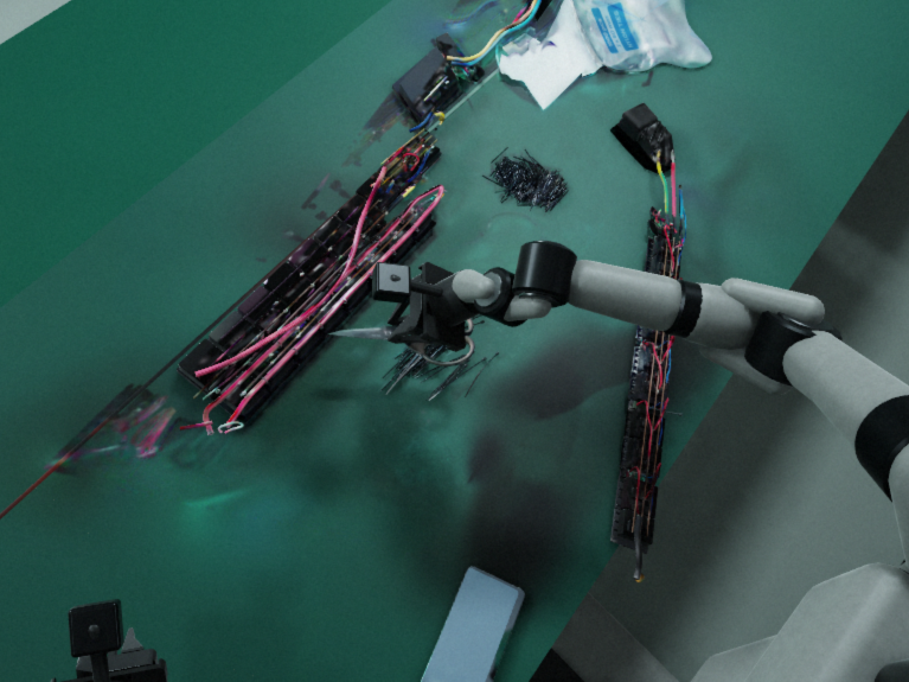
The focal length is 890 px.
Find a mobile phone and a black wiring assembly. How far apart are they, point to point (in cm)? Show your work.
Mobile phone: pixel (469, 617), depth ≈ 106.2 cm
Black wiring assembly: pixel (651, 369), depth ≈ 124.0 cm
Offset in the image plane ≈ 38.2 cm
Depth offset = 124.0 - 106.2 = 17.8 cm
Distance = √(offset in the image plane² + depth offset²) = √(38.2² + 17.8²) = 42.1 cm
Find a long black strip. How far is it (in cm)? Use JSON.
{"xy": [287, 350], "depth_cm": 118.7}
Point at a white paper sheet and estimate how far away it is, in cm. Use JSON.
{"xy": [552, 69], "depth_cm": 151.7}
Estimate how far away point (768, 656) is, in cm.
77.2
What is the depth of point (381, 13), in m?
1.52
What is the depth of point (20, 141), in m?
1.30
